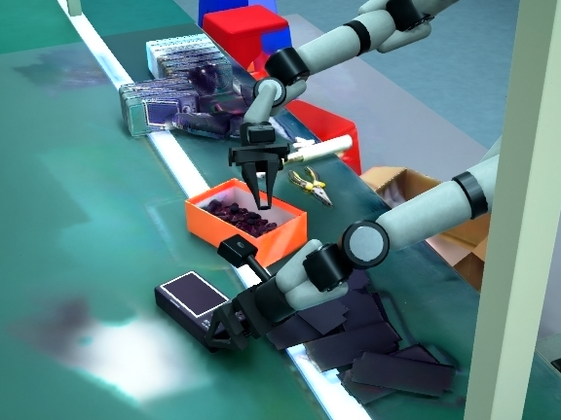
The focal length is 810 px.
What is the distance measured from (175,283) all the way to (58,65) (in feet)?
3.596

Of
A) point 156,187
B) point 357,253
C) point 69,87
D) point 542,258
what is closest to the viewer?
point 542,258

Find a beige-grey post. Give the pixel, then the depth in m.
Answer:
(545, 121), 0.531 m

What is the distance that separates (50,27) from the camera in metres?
2.421

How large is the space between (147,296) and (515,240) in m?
0.837

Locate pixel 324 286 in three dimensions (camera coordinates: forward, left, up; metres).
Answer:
(1.081, -0.059, -0.102)

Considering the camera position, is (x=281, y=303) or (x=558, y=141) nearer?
(x=558, y=141)

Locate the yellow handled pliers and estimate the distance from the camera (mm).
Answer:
(316, 183), 1573 mm

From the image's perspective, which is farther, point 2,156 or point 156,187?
point 2,156

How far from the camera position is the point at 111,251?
1.426m

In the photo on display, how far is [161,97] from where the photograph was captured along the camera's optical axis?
1771mm

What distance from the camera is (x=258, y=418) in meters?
1.085

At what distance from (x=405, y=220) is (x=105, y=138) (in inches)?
36.62

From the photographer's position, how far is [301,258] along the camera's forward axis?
1.098 meters

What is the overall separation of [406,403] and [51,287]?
617mm

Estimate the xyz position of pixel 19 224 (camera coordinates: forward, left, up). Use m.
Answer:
(1.509, 0.479, -0.026)

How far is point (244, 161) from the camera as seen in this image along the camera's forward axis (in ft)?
4.392

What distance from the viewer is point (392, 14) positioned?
4.909ft

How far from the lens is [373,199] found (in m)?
1.540

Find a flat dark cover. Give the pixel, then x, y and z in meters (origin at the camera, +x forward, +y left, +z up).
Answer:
(381,336), at (1.193, -0.149, -0.188)
